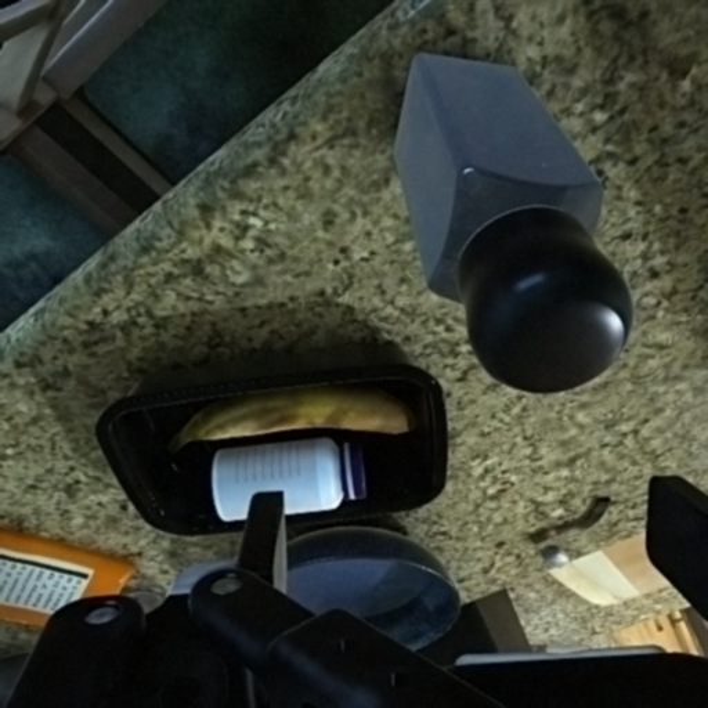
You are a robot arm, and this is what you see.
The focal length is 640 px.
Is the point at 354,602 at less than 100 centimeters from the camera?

Yes.

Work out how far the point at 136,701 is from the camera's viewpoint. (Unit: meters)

~0.097 meters.

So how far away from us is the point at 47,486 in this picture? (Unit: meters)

~0.492 meters.

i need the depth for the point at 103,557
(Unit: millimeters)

~554 millimeters.

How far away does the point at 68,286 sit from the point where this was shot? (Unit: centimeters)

~38.7 centimeters.

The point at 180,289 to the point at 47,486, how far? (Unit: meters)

~0.223 meters.

